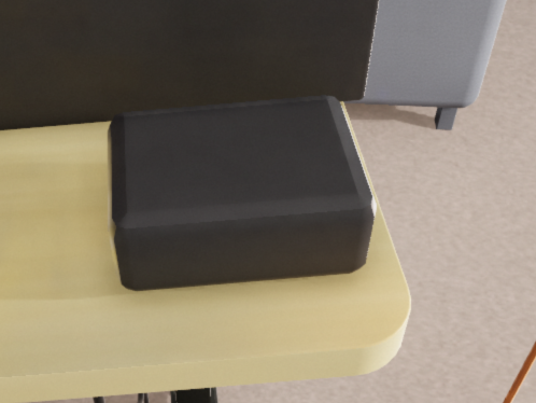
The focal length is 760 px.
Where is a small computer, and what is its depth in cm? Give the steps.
Location: (257, 185)
Opposite edges: (107, 203), (368, 181)
Apparent span = √((368 - 107)² + (203 - 181)²) = 262 px
True span ≈ 10.2 cm
Distance = focal length · true span / apparent span = 760 · 10.2 / 262 = 29.6 cm
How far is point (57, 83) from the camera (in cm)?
37.7
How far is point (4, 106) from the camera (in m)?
0.386
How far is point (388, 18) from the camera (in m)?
1.715
